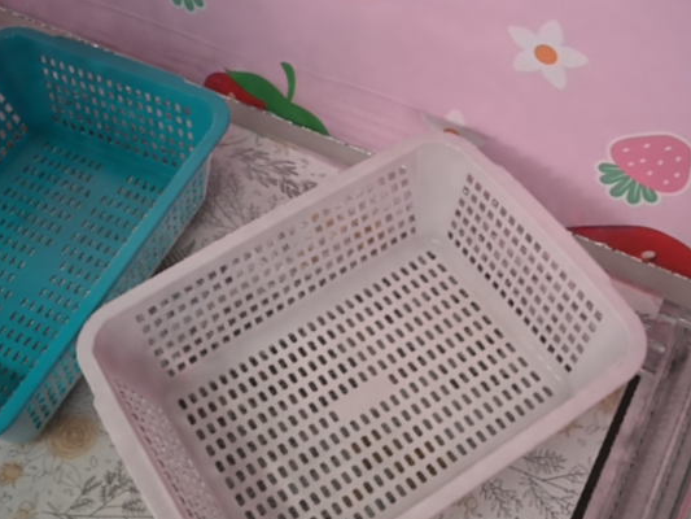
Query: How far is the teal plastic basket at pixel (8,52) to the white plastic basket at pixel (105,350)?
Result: 34.3 centimetres or so.
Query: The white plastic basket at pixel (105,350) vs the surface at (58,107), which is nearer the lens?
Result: It looks like the white plastic basket at pixel (105,350) is nearer.
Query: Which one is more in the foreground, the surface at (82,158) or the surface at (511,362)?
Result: The nearer one is the surface at (511,362).
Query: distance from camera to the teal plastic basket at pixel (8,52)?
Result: The teal plastic basket at pixel (8,52) sits about 87.7 centimetres away.
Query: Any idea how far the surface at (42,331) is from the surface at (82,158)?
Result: About 18.9 centimetres, straight-line.
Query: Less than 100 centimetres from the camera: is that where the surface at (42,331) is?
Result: yes
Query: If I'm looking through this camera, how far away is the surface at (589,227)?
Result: 84.2 centimetres from the camera.
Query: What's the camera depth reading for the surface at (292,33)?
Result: Around 84.8 centimetres.
